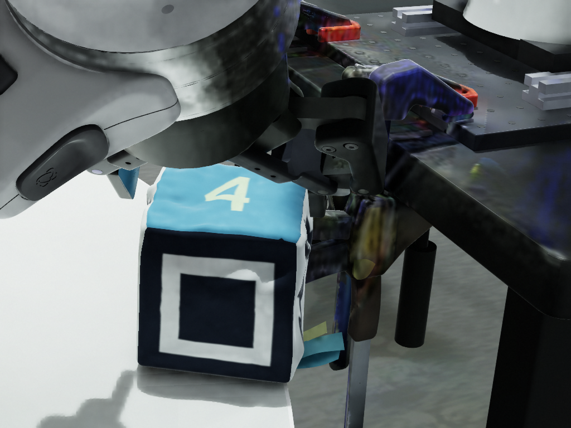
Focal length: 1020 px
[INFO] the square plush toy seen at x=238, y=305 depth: 49cm.
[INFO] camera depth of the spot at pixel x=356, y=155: 40cm.
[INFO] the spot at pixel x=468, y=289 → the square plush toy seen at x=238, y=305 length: 170cm.
